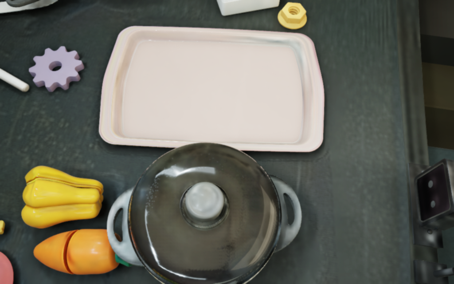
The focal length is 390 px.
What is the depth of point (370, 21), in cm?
46.9
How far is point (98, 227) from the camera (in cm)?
34.5
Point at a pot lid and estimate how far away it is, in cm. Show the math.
Pixel: (181, 237)
Endpoints: (127, 213), (281, 213)
Size in the image = 281 − 127 = 154 px
Physical size ≈ 11.2 cm
Distance from the camera = focal length × physical size ÷ size in the image = 390 × 11.2 ÷ 154 = 28.4 cm
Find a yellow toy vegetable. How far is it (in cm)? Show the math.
Pixel: (42, 202)
Endpoints: (60, 222), (63, 183)
Size in the image = √((63 − 60)² + (222 − 183)²) = 39 px
Physical size ≈ 3.2 cm
Distance from the camera = focal length × physical size ÷ size in the image = 390 × 3.2 ÷ 39 = 32.0 cm
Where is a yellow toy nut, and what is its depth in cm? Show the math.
Pixel: (285, 18)
Endpoints: (278, 15), (306, 15)
Size in the image = 306 − 278 = 28 px
Physical size ≈ 3.4 cm
Distance from the camera = focal length × physical size ÷ size in the image = 390 × 3.4 ÷ 28 = 47.4 cm
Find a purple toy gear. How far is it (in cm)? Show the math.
Pixel: (41, 73)
Endpoints: (33, 81), (79, 57)
Size in the image = √((79 − 33)² + (81 − 57)²) = 52 px
Physical size ≈ 5.4 cm
Distance from the camera = focal length × physical size ÷ size in the image = 390 × 5.4 ÷ 52 = 40.5 cm
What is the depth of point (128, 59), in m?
0.426
